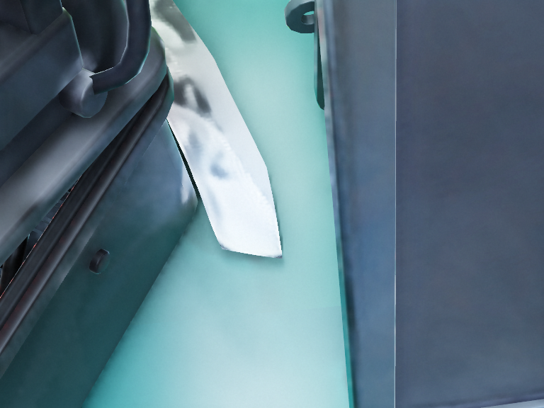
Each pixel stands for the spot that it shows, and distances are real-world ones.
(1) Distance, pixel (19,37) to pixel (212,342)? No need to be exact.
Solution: 12 centimetres
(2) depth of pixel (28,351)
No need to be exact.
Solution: 14 centimetres
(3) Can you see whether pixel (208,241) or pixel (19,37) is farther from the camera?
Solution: pixel (208,241)
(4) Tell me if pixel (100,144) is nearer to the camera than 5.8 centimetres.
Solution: no
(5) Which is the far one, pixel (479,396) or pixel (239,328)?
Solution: pixel (239,328)
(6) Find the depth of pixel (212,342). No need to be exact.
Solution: 19 centimetres
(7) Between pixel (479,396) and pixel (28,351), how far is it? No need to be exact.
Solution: 10 centimetres
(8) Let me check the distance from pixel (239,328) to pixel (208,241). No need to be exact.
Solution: 3 centimetres
